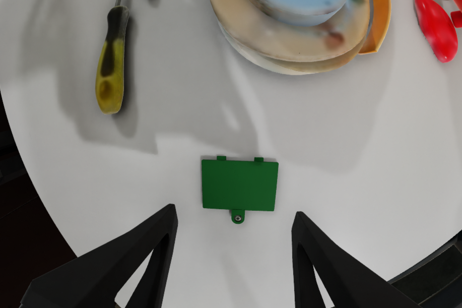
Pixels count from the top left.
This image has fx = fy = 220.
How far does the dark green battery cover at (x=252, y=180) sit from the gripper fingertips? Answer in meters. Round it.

0.03

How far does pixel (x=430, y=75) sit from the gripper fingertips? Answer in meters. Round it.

0.17

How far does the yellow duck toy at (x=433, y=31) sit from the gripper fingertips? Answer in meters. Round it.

0.19

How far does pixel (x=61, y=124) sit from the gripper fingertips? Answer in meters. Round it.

0.15

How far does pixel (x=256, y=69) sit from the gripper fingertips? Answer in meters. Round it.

0.08

